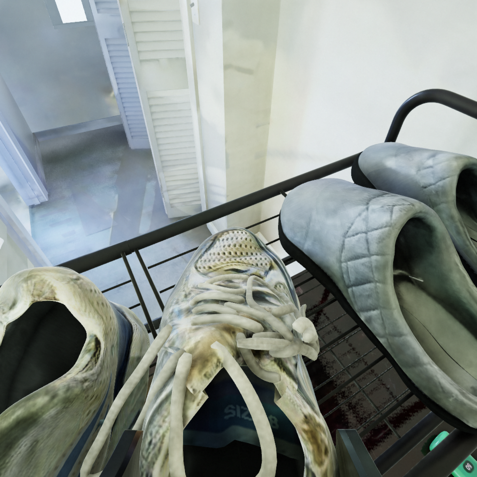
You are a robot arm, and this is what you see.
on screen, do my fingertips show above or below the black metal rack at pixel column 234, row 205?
below

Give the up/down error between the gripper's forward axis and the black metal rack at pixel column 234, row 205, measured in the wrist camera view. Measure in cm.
10.9 up

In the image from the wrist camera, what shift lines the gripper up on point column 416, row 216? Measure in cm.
14.0 right, 9.4 up

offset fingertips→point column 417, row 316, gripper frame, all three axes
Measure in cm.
14.0 right, 1.5 up, 11.0 forward

